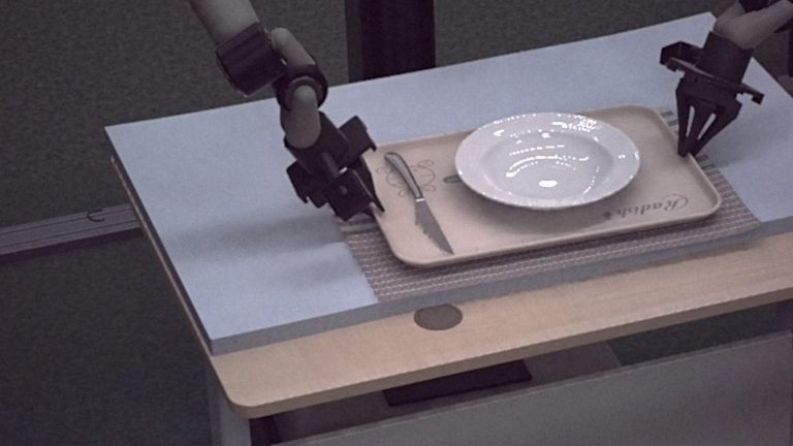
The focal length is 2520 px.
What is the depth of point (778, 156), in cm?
293.5
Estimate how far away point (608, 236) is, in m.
2.794
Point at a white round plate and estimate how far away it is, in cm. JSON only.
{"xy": [535, 154], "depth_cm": 291.8}
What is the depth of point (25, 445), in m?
3.615
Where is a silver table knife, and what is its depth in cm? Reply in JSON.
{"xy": [427, 220], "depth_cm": 281.3}
